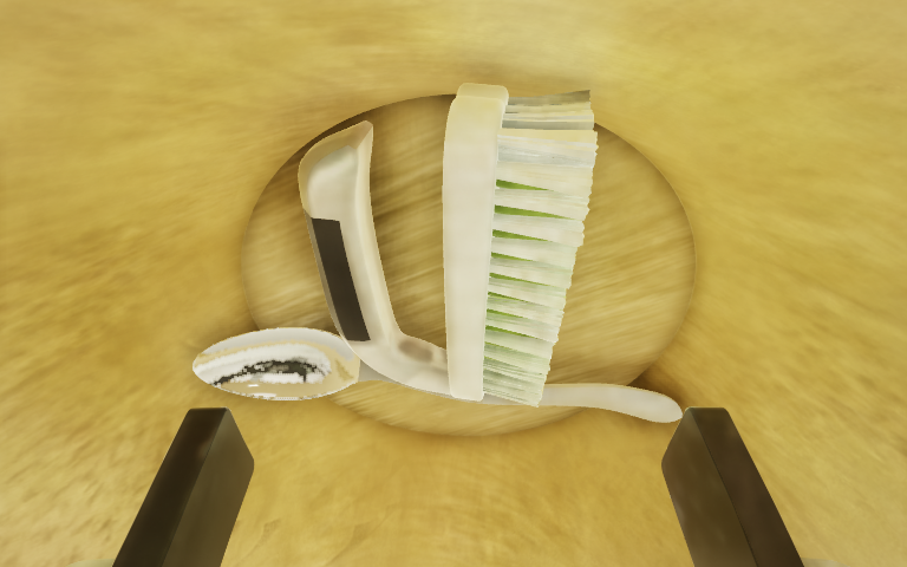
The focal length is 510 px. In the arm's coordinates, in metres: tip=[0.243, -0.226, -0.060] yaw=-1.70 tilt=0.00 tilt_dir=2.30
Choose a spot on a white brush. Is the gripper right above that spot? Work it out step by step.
White brush: at (546, 161)
Going straight down, the gripper lands at: (456, 314)
Gap right in the picture: about 0.018 m
Gap up in the picture: about 0.044 m
Picture right, in the arm's axes = (cos(yaw), sin(yaw)) = (cos(-1.70), sin(-1.70)) = (-0.129, -0.992)
Picture up, in the arm's axes = (-sin(yaw), cos(yaw)) = (0.992, -0.129)
Move = gap right * picture right + gap up * picture up = 0.018 * (-0.129, -0.992) + 0.044 * (0.992, -0.129) = (0.041, -0.024) m
Goal = tip + move = (0.243, -0.226) + (0.041, -0.024) = (0.284, -0.250) m
Length of the move = sqrt(0.041^2 + (-0.024)^2) = 0.048 m
Lined up (within 0.02 m)? 0.048 >= 0.02, so no
